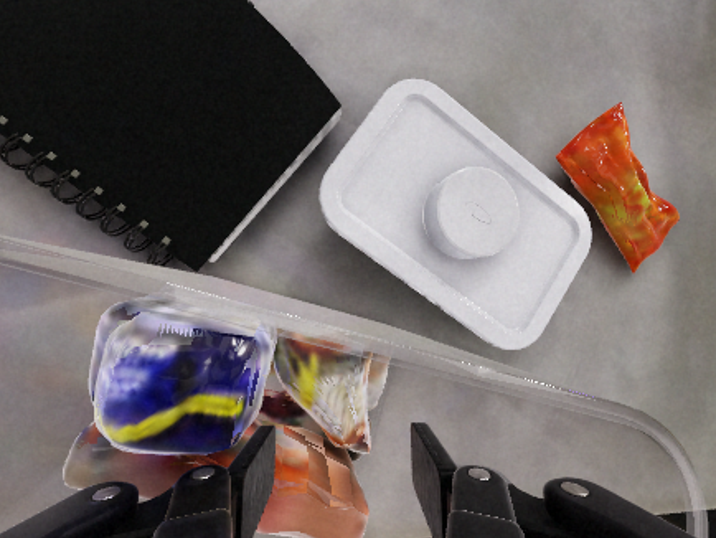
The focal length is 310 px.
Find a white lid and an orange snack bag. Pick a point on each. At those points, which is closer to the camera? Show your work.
White lid: pixel (477, 218), depth ~ 16.7 cm
Orange snack bag: pixel (612, 165), depth ~ 20.8 cm
Comparison: 16.7 < 20.8
Closer to the camera: white lid
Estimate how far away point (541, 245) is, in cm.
19.1
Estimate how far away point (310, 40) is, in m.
0.206
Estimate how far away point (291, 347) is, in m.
0.153
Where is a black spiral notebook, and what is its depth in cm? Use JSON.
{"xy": [207, 157], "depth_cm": 17.1}
